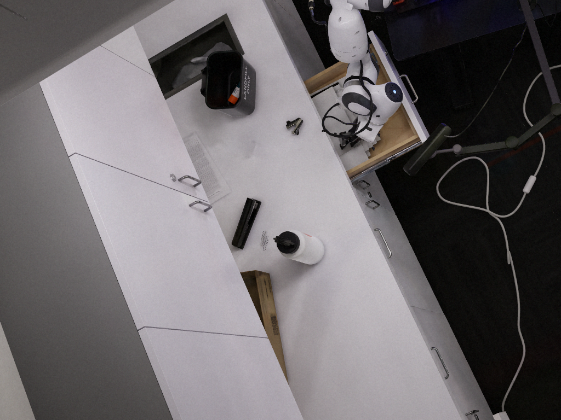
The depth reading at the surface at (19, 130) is 2.52 m.
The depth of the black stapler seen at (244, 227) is 3.57 m.
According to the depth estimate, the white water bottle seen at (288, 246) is 3.30 m from the camera.
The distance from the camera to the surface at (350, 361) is 3.43 m.
